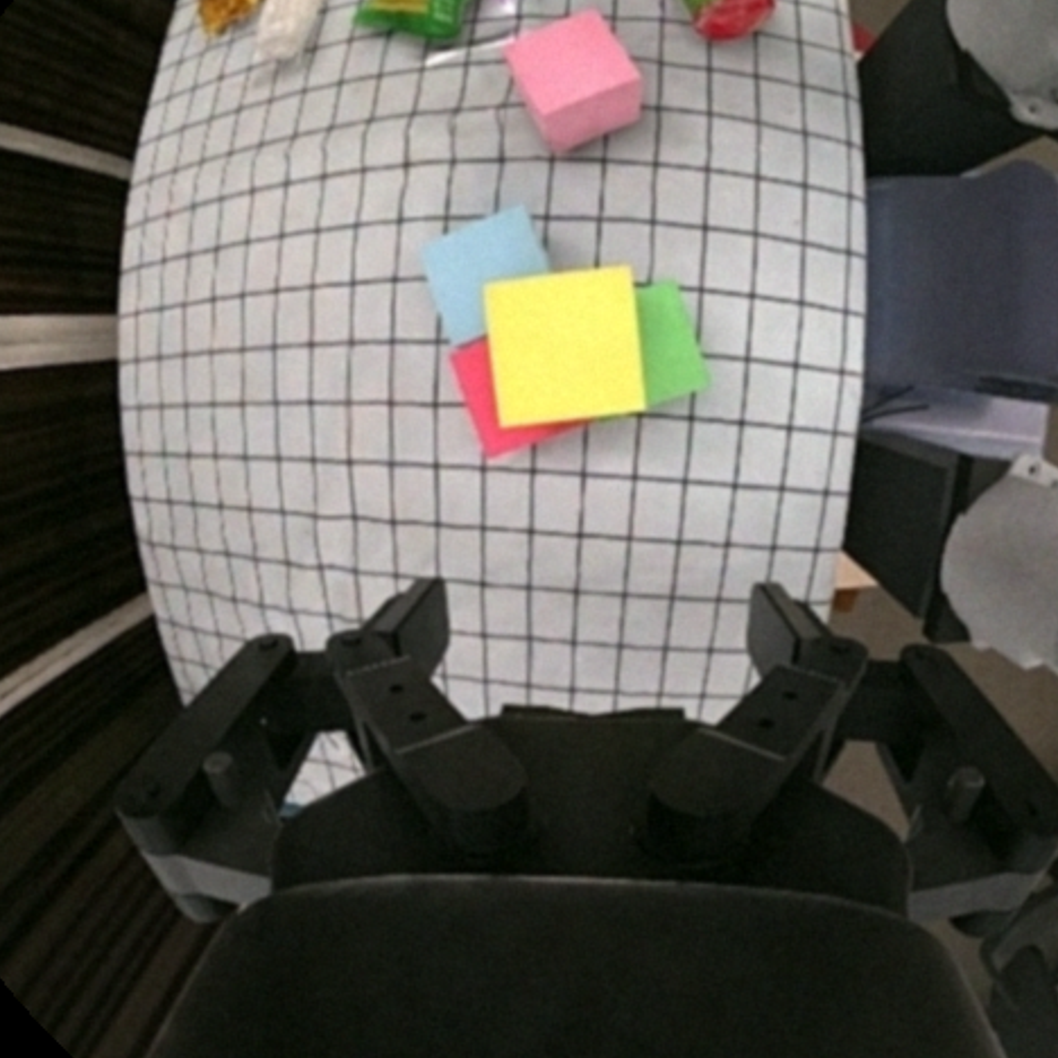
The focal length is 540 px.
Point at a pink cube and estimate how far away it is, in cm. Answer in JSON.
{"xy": [559, 82], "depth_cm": 26.8}
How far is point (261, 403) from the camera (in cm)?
38.7
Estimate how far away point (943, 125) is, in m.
0.389
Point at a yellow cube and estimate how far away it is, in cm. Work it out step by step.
Pixel: (543, 349)
Edge pixels: (491, 355), (639, 337)
Span in the image = √((639 - 491)² + (355 - 337)²) = 149 px
True span ≈ 7.1 cm
Depth = focal length · true span / span in the image = 540 · 7.1 / 149 = 25.7 cm
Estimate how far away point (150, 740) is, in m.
0.519
